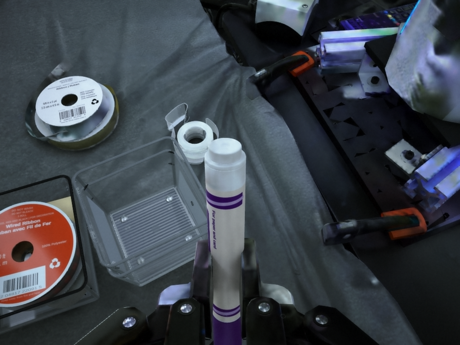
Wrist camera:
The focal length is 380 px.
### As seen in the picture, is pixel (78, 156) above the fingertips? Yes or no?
yes

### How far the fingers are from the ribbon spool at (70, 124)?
346 mm

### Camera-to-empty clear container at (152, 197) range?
414 mm

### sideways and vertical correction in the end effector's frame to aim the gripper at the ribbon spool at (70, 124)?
186 mm left, 30 mm down

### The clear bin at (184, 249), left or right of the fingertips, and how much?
40 mm left

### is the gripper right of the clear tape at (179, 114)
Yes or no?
yes

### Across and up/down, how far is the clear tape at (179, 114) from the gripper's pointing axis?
64 mm left, 33 mm down

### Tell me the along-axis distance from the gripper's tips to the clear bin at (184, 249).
144 mm

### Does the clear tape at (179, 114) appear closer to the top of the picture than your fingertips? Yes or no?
yes

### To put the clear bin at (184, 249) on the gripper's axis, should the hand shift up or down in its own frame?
down

